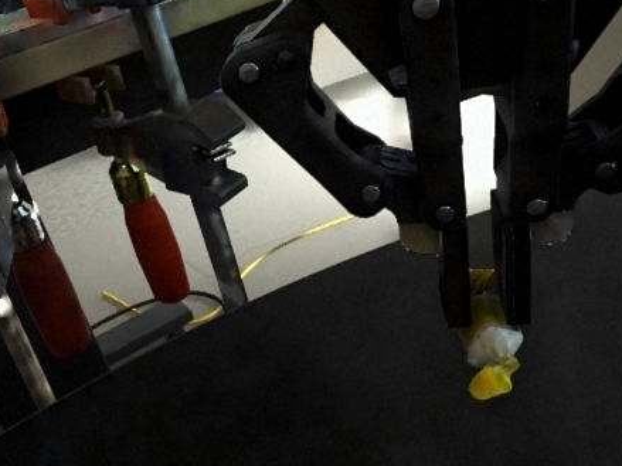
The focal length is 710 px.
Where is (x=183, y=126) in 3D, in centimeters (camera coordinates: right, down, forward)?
(-5.9, -4.9, 32.2)

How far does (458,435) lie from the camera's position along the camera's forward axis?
0.215m

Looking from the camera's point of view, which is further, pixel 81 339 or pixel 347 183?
pixel 81 339

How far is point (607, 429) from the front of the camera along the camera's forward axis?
0.209 metres

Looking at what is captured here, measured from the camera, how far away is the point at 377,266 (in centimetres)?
29.4

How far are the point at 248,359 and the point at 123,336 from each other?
1187 mm

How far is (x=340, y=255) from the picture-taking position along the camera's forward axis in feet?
5.392

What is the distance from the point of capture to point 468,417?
0.723 ft

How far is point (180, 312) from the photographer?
141.8 centimetres

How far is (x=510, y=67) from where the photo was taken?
0.173m

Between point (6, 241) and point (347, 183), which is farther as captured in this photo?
point (6, 241)

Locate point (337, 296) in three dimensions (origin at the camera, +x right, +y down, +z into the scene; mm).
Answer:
(10, 25, 281)

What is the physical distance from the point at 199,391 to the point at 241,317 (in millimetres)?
41

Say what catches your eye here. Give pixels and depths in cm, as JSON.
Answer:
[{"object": "sweet", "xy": [489, 349], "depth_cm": 21.2}]

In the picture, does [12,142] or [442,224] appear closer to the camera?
[442,224]

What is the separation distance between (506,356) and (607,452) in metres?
0.035

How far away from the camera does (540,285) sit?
0.880ft

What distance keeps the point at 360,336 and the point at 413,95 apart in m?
0.113
